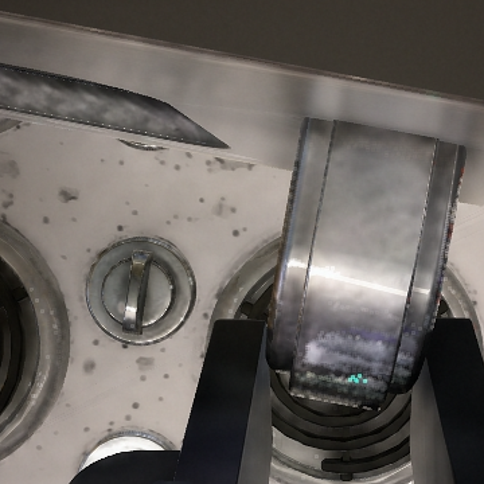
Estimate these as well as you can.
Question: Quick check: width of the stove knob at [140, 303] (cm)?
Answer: Roughly 3.5 centimetres

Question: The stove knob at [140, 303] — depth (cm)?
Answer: Roughly 46.9 centimetres

